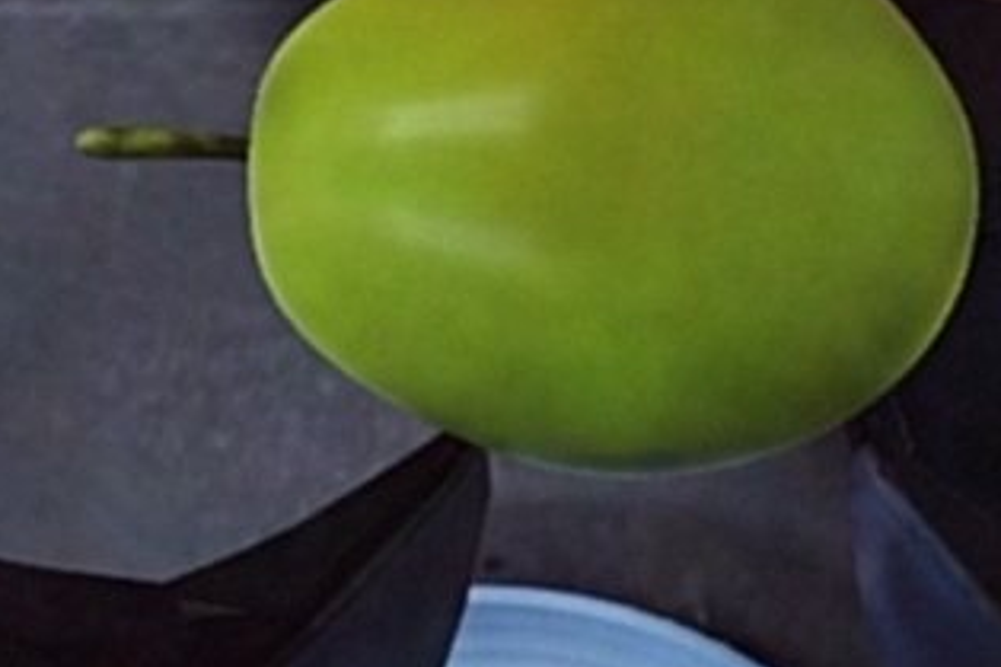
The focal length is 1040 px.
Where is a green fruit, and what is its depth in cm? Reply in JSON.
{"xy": [492, 224], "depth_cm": 9.4}
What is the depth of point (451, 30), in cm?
9.7
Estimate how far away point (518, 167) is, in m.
0.093
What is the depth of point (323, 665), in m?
0.080
